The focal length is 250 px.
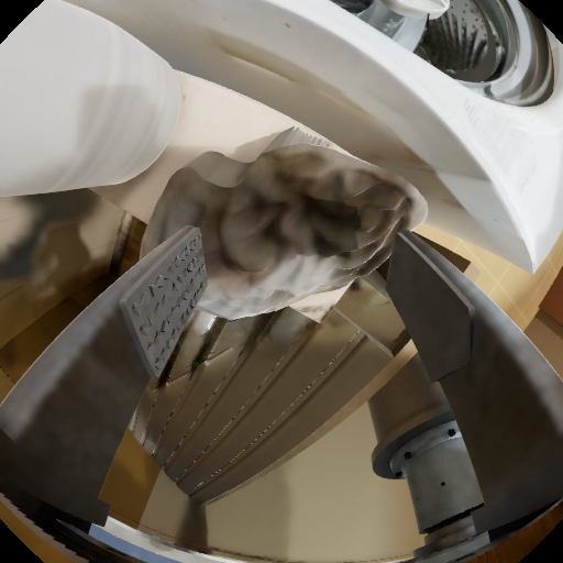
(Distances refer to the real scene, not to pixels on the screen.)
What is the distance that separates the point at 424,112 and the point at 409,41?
0.380 meters

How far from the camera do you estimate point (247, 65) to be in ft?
0.615

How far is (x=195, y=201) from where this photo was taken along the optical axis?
0.347ft

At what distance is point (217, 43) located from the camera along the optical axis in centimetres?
15.3

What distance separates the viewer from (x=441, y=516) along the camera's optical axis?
14.2cm

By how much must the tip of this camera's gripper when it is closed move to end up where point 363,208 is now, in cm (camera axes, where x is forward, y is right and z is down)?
(1.5, 3.1, -2.5)

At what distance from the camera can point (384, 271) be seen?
10.73 inches

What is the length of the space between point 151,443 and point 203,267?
47.8 centimetres

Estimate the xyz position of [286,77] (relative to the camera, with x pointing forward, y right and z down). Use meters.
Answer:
(0.182, 0.005, -0.189)

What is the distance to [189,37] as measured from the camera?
153 millimetres

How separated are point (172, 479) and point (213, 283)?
514mm

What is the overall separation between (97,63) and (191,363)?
0.283 metres

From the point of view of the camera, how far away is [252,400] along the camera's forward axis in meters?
0.242

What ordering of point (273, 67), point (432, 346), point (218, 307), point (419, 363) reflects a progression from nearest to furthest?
point (432, 346), point (218, 307), point (273, 67), point (419, 363)

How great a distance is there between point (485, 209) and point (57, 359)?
0.915ft

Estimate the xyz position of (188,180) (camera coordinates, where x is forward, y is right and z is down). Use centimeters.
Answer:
(10.5, -4.3, -4.6)

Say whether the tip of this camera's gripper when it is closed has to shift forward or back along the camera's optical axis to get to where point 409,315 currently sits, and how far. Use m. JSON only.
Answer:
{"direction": "back", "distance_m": 0.020}

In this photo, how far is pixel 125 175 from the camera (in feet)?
0.366

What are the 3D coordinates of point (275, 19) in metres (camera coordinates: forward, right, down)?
(0.090, -0.003, -0.151)

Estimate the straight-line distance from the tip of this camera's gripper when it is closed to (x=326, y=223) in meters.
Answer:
0.029

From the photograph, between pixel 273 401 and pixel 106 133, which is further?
pixel 273 401

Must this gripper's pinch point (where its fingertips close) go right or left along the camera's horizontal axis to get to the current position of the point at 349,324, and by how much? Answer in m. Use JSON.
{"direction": "right", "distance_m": 0.047}

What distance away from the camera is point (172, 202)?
108 millimetres

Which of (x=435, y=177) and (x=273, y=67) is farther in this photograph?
(x=435, y=177)

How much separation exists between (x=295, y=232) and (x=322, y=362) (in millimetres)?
132

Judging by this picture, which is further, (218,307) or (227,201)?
(218,307)

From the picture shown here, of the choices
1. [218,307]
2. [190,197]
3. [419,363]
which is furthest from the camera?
[419,363]
